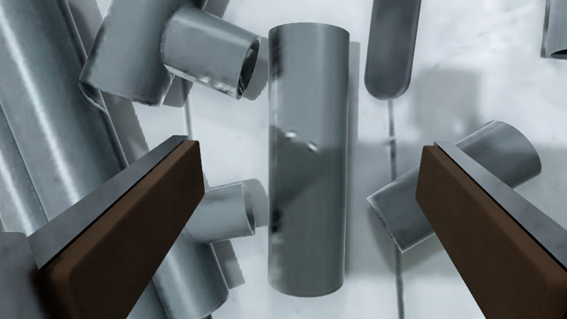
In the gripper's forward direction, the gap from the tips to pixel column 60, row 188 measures 3.5 centimeters.
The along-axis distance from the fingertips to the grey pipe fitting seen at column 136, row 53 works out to 5.2 centimeters.
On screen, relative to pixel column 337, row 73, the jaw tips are lower.
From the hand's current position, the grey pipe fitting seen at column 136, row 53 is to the left.
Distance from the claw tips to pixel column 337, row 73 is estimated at 5.4 centimeters.
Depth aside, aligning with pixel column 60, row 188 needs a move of 9.4 centimeters left and 2.3 centimeters down.
